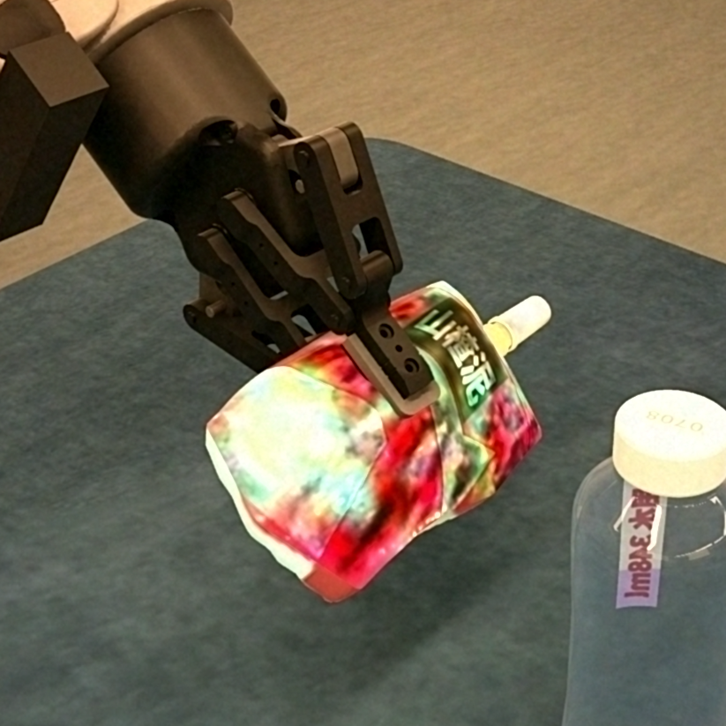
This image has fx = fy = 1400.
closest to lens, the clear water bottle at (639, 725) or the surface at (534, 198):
clear water bottle at (639, 725)
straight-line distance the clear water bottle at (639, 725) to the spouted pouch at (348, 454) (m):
0.137
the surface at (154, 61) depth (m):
0.517
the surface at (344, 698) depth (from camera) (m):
0.571
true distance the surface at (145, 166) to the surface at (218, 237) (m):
0.042
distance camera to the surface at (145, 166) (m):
0.520
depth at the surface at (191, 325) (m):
0.586
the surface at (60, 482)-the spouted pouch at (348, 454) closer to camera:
spouted pouch at (348, 454)
